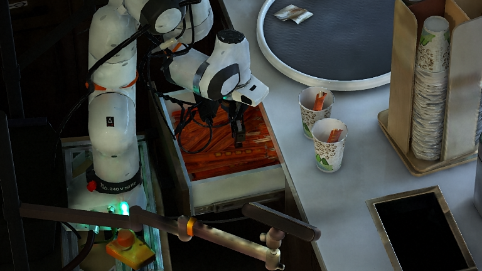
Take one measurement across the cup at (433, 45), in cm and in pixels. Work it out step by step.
True size: about 13.5 cm
Edges: (431, 73), (436, 15)
Size in pixels = sqrt((436 - 431)^2 + (73 - 15)^2) = 58 px
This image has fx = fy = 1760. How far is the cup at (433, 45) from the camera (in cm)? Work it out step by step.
Distance = focal length * true size / size in pixels = 1760 * 13.5 / 58 = 409.7 cm
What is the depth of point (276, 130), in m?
4.41
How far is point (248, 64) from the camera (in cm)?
429.7
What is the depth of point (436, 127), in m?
4.21
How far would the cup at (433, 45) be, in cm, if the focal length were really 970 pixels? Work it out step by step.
Distance = focal length * true size / size in pixels = 970 * 13.5 / 58 = 225.8 cm
